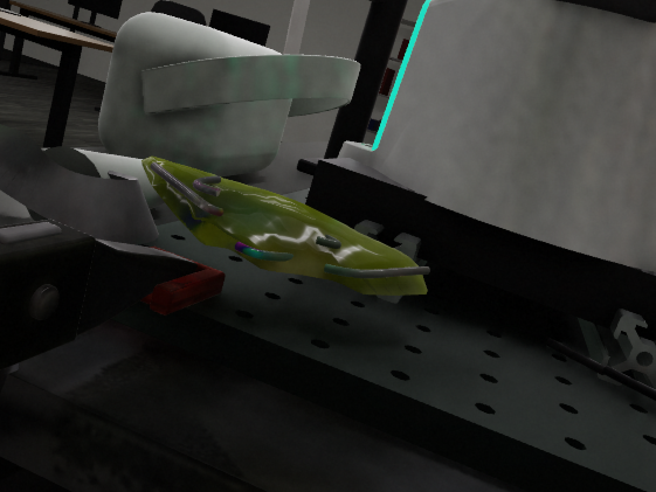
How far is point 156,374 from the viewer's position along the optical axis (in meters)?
0.181

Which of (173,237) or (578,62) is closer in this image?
(578,62)

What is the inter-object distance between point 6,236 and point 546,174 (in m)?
0.187

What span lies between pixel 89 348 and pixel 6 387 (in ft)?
0.087

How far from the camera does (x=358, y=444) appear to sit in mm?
177

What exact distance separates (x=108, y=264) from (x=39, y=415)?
3.9 cm

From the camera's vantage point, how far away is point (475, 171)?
0.852 feet

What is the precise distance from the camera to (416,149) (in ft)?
0.930

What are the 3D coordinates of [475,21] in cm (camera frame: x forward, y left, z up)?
(27.5, -6.0, 9.1)

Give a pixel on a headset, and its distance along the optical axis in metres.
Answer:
[237,81], 0.375 metres

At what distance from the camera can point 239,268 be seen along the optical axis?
0.823ft

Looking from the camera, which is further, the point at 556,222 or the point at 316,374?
the point at 556,222

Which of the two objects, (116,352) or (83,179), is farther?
(83,179)

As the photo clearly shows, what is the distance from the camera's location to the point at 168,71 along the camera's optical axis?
38.0cm

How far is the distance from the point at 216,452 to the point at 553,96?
0.580 ft

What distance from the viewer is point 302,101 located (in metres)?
0.543

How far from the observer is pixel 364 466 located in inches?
6.60

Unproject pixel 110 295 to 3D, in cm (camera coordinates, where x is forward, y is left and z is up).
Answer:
(17.1, 5.5, -1.3)
